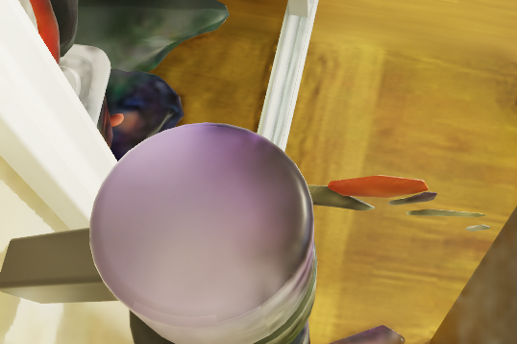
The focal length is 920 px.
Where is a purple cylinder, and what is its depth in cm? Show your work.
Location: (230, 222)
Edges: (89, 236), (314, 236)
Size in the image = 314 - 89 = 225 px
Actual size: about 8.3 cm
Depth = focal length * actual size / size in the image = 920 * 8.3 / 225 = 33.9 cm
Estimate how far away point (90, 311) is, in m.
0.700
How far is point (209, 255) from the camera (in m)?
0.338
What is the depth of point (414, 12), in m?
2.133
